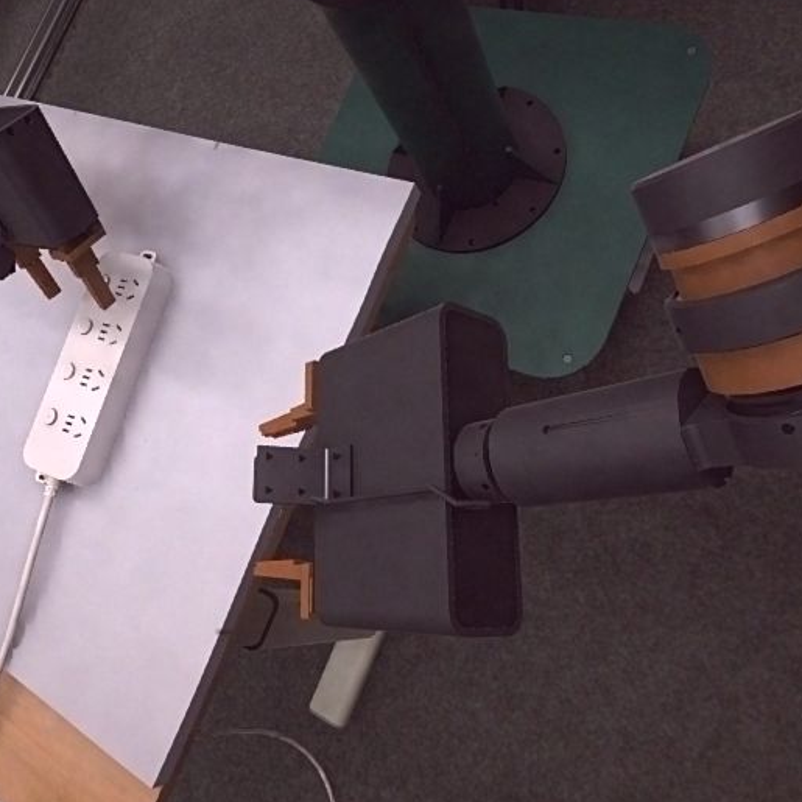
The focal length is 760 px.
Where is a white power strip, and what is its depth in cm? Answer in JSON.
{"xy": [97, 346], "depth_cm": 65.4}
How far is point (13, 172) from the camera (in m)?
0.510
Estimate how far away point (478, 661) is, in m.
1.127
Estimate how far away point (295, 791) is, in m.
1.184
